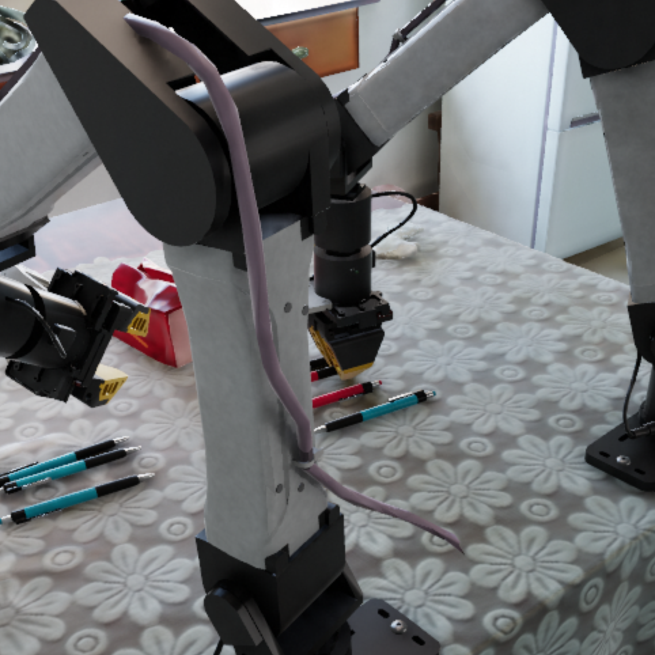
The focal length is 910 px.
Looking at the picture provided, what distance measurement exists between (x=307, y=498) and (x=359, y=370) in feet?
1.401

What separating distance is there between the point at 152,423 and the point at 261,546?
430mm

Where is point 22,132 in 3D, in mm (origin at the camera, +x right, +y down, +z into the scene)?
(-160, -102, 479)

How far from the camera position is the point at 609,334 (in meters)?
1.028

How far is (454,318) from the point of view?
107.4 cm

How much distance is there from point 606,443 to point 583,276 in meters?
0.375

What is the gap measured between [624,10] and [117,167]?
43.2 cm

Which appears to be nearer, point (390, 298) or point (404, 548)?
point (404, 548)

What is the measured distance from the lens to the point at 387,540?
74.0 centimetres

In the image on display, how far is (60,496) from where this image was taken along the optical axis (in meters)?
0.788

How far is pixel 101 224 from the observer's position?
4.501 ft

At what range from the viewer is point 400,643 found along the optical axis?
2.061 feet

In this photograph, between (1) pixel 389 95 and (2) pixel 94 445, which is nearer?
(1) pixel 389 95

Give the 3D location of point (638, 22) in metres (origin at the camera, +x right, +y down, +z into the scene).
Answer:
(0.220, -0.215, 0.677)

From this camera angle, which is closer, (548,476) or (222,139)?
(222,139)

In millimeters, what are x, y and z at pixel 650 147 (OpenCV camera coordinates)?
(250, -139, 733)

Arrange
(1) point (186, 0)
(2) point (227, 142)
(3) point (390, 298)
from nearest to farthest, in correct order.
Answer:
(2) point (227, 142) → (1) point (186, 0) → (3) point (390, 298)

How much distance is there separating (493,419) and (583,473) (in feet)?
0.361

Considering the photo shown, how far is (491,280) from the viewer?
1.157 m

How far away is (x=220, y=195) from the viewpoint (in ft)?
1.257

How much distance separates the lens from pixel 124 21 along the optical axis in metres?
0.401

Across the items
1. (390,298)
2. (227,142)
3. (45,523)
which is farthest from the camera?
(390,298)

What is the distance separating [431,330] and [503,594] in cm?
41.7
